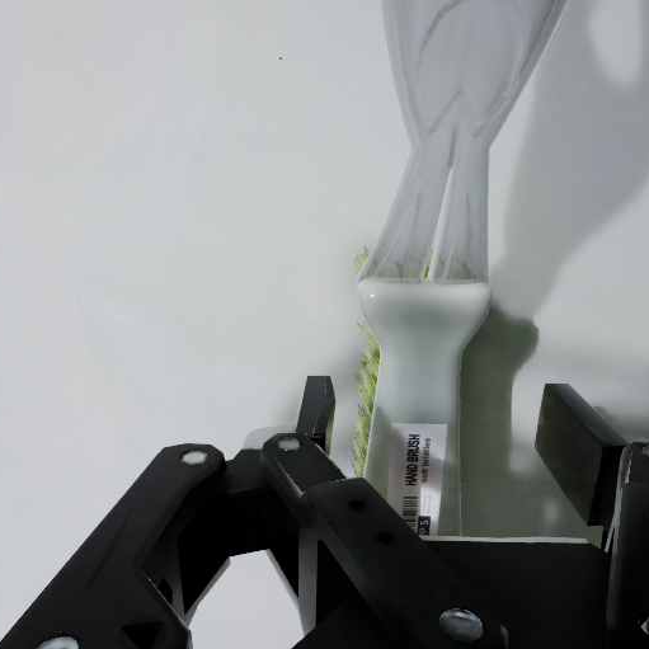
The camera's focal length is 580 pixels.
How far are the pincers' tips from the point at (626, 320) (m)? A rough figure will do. 0.09 meters
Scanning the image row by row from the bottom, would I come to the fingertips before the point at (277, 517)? no
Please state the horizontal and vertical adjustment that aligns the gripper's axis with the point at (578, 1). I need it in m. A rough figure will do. right by 0.05 meters and up by 0.11 meters
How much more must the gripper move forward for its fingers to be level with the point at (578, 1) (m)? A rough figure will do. 0.05 meters
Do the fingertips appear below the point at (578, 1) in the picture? yes
